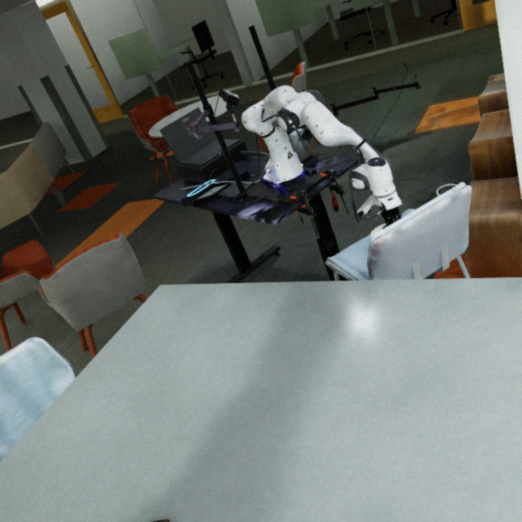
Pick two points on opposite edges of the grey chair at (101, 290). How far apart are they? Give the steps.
Physical span ~ 51.5 cm
Edges: (65, 319), (138, 262)
Span in the image = sqrt((138 - 65)**2 + (319 - 262)**2) = 93 px
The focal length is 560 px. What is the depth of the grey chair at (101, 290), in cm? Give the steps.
Distance = focal length * physical span / span in the image = 560 * 51.5 / 93 = 310.1 cm
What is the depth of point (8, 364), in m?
2.187
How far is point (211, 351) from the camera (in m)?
1.628
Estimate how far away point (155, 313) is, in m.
1.931
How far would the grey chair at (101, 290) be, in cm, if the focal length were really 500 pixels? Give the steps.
Distance = focal length * physical span / span in the image = 500 * 51.5 / 93 = 276.9 cm
